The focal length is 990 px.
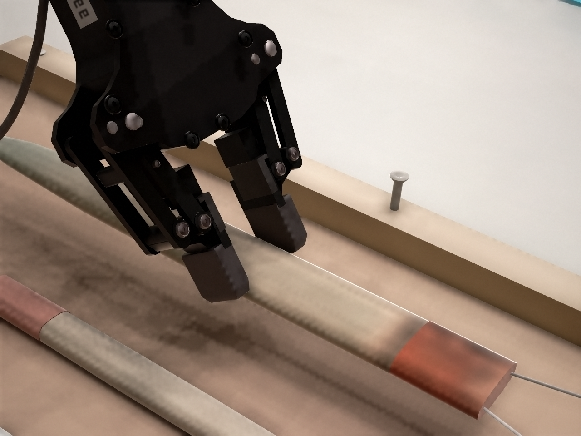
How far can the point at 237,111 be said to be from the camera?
339 millimetres

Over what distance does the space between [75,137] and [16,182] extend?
12.5cm

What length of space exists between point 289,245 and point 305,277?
0.018 m

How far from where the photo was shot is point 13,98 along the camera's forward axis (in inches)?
19.24

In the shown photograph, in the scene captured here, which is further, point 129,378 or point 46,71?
point 46,71

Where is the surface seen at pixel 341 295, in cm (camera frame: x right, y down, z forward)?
(1.7, 2.6, 33.6)

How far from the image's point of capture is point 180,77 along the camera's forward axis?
0.324 meters

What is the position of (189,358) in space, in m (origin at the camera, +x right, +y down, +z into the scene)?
(-0.035, 0.049, 0.345)

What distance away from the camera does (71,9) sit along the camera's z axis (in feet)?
1.043

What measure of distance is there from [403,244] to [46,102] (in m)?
0.201

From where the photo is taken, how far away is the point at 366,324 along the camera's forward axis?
1.067 ft

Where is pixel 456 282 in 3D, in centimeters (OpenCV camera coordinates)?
(6.5, 2.5, 38.7)

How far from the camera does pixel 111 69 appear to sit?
31.0cm

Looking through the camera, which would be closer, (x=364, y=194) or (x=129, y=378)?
(x=129, y=378)

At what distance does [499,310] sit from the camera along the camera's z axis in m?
0.379

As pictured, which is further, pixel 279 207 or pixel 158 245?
pixel 279 207

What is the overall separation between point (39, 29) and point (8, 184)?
0.117m

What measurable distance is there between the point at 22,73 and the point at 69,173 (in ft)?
0.430

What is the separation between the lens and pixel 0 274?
0.375 meters

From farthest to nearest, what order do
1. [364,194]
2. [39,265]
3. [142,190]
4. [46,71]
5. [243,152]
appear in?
[46,71]
[364,194]
[39,265]
[243,152]
[142,190]

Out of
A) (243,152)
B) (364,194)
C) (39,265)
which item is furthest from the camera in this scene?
(364,194)

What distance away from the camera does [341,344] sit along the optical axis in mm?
323

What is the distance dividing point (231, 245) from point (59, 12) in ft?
0.311
